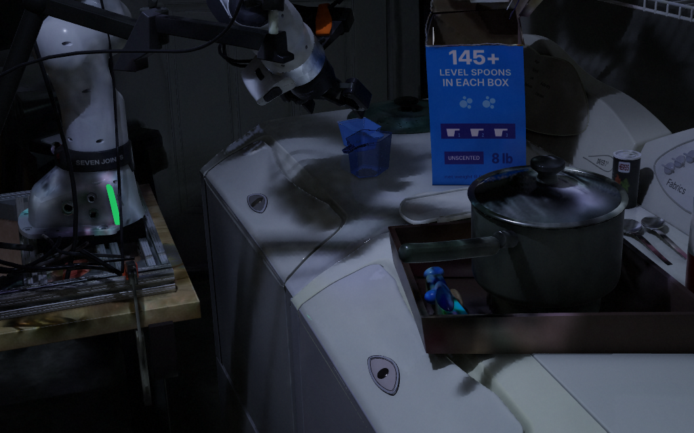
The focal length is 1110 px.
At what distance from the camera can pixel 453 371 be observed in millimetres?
1330

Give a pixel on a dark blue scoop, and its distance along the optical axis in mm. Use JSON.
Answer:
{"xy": [372, 145], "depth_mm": 1930}

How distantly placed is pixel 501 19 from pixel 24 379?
1.913 meters

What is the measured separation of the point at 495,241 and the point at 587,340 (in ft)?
0.540

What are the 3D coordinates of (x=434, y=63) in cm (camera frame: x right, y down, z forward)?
(14.3, -25.2, 182.8)

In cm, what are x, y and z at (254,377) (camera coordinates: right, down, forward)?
(-17.6, 30.6, 211.8)

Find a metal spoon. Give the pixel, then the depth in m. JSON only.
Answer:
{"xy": [659, 222], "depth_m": 1.678}

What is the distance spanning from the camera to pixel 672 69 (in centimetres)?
233.8

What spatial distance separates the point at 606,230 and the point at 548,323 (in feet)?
0.432

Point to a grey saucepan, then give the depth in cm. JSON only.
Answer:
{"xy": [552, 283], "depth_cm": 133.0}

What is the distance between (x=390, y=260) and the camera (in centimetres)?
163.4

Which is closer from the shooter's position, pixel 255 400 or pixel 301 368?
pixel 301 368

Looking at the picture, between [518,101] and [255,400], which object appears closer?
[518,101]

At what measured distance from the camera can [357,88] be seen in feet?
5.647

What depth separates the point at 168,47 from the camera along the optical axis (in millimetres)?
3631

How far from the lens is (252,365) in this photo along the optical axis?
6.951 feet

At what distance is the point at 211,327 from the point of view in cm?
352.6

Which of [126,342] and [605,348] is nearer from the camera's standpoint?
[605,348]

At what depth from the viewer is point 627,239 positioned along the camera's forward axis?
1.645 m

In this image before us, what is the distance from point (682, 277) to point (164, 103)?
247.5cm
